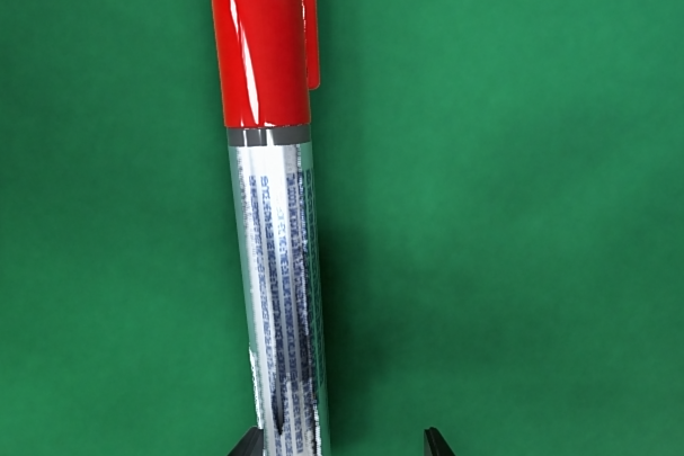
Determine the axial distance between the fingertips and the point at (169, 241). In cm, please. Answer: around 0.6 cm
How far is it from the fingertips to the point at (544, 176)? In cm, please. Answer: around 8.0 cm
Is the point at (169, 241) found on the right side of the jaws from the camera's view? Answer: no
